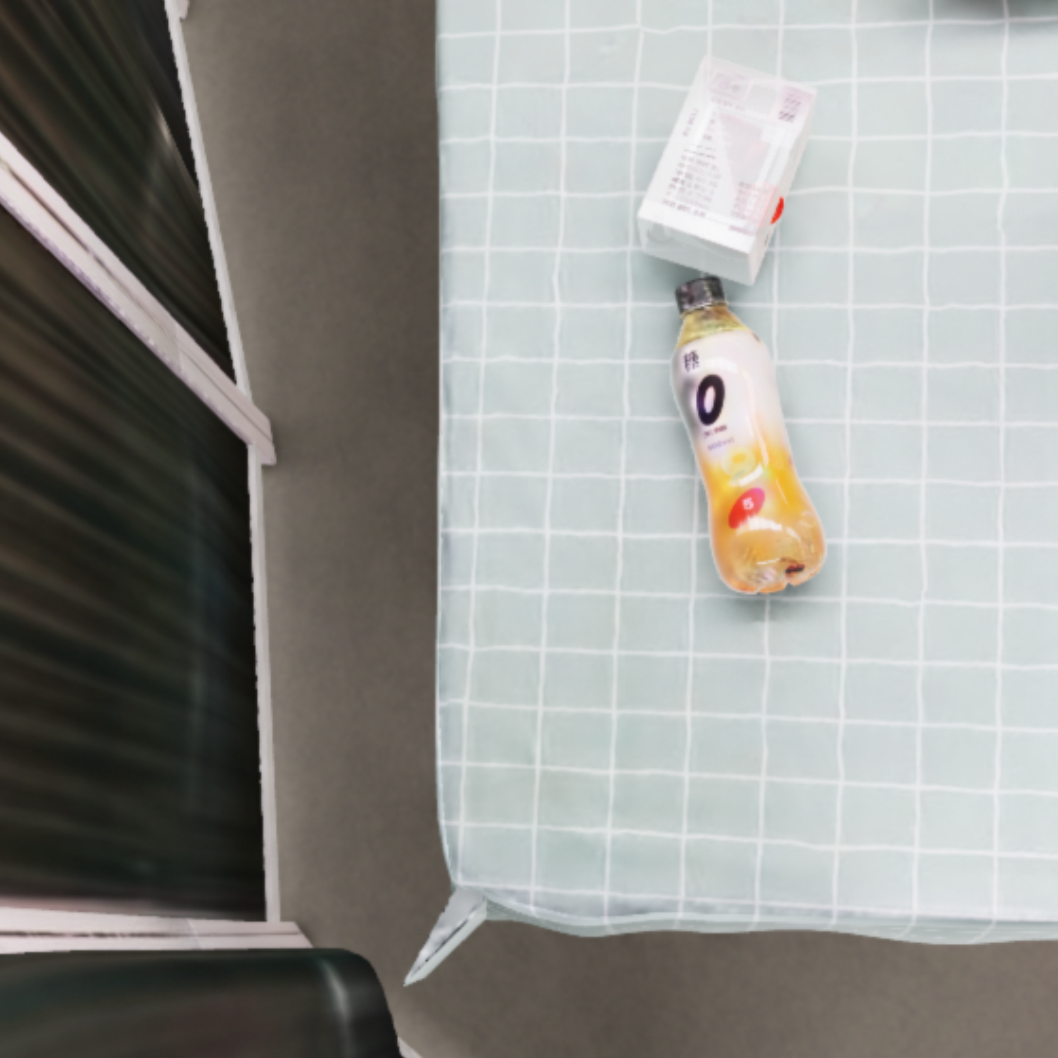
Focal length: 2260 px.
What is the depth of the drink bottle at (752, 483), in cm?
146.6
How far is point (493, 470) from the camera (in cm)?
151.0
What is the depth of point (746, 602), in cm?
146.2
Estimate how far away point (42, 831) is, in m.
1.479
